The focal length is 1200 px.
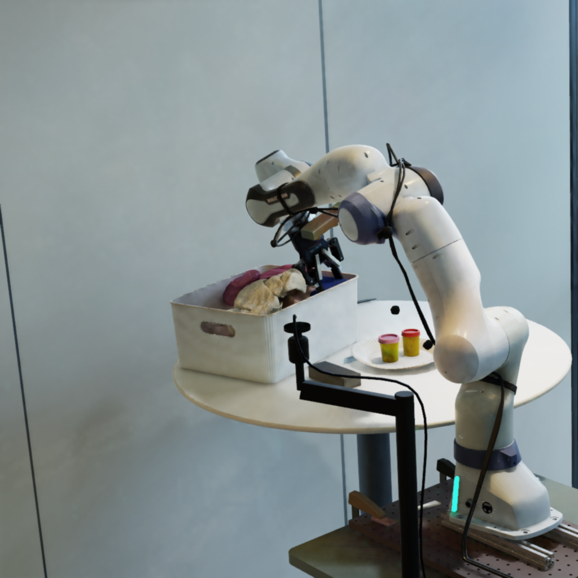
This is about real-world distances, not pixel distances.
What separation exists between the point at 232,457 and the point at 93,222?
836 millimetres

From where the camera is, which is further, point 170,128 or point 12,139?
point 170,128

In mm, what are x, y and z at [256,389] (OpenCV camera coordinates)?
(-71, 219, 2603)

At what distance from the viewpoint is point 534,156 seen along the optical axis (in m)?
3.90

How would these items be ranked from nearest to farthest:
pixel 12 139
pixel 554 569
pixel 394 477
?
pixel 554 569 < pixel 12 139 < pixel 394 477

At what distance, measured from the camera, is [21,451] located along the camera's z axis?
3.09 m

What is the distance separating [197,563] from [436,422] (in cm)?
135.3

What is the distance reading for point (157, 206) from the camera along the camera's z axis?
3.17 meters

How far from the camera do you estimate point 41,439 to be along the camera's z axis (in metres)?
3.12

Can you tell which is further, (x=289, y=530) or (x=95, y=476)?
(x=289, y=530)

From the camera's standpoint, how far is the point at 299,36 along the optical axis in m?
3.31

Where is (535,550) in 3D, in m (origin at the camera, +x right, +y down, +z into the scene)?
(0.451, 0.478, 2.187)

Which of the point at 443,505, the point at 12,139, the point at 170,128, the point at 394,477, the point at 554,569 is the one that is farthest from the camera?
the point at 394,477

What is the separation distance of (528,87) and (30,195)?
66.77 inches

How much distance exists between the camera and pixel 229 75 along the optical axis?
3.22 meters

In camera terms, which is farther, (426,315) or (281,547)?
(281,547)

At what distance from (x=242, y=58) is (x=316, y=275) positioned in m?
0.75

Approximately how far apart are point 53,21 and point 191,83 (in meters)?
0.41

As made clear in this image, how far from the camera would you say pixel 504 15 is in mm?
3710

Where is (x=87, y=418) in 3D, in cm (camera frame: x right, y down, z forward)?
(-53.4, 34.4, 318.1)

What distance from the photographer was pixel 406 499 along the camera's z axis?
200.0 centimetres

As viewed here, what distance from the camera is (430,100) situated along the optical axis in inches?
142.25

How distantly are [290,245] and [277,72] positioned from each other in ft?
1.62
